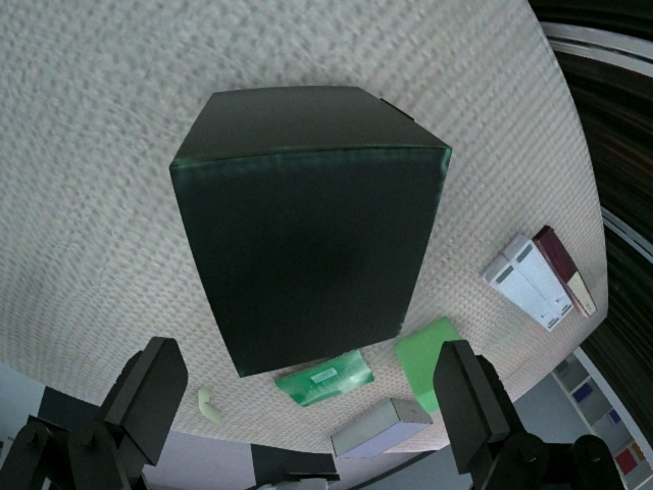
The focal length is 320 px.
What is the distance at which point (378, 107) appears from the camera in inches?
4.99

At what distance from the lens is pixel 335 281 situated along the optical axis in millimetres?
115

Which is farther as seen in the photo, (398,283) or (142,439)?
(398,283)

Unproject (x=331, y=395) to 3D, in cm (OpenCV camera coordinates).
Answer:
(0.6, 18.1, 35.3)

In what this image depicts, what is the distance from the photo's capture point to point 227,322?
110mm

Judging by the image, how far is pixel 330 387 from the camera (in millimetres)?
331

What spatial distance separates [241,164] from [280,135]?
19 millimetres

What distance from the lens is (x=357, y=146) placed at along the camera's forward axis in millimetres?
87

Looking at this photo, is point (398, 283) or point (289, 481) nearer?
point (398, 283)

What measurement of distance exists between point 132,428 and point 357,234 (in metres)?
0.089

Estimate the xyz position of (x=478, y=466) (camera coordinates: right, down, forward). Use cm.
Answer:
(3.8, 5.6, 6.0)

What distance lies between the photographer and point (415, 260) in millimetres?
122

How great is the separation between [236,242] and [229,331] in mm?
40

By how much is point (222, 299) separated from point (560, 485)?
114mm

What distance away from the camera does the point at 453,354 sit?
0.083m

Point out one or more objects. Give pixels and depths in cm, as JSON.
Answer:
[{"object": "long white slab", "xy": [506, 272], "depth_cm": 27.8}, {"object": "green packet", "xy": [311, 379], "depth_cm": 31.4}, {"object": "black box", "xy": [281, 282], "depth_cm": 10.7}, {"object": "shallow rectangular box", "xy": [394, 430], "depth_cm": 39.1}]

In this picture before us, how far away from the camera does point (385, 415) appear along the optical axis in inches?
15.58

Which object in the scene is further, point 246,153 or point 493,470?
point 246,153
